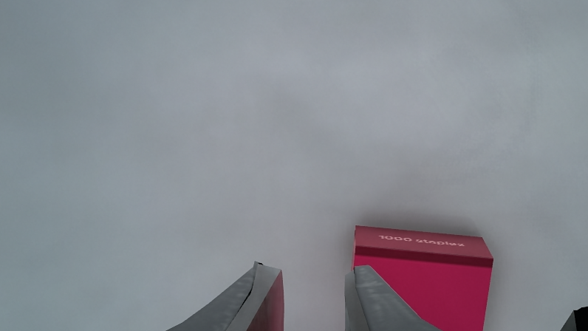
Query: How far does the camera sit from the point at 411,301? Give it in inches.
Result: 7.2 inches
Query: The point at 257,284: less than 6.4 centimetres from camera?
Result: no
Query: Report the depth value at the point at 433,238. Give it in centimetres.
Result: 19.1 centimetres
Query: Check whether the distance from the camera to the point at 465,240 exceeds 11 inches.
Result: no
